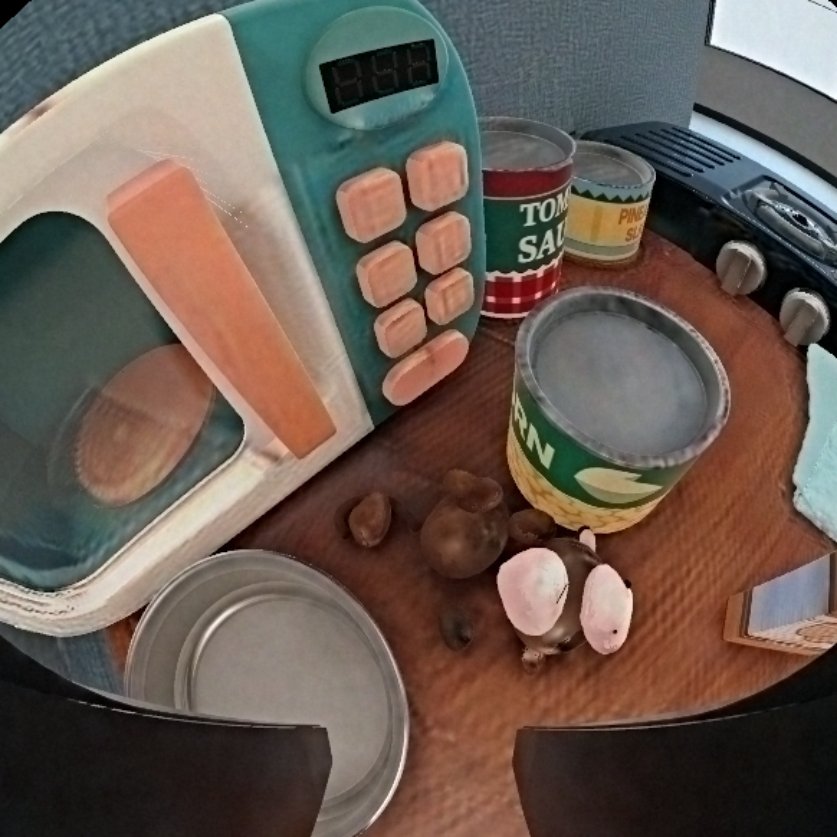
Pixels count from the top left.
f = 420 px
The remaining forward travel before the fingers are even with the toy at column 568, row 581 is 4 cm.
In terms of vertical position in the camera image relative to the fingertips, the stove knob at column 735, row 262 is further up.
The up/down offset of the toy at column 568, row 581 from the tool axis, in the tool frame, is 2 cm up.
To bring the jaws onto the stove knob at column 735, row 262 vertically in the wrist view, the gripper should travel 16 cm up.
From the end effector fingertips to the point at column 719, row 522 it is 14 cm.
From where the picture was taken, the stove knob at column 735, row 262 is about 17 cm away.
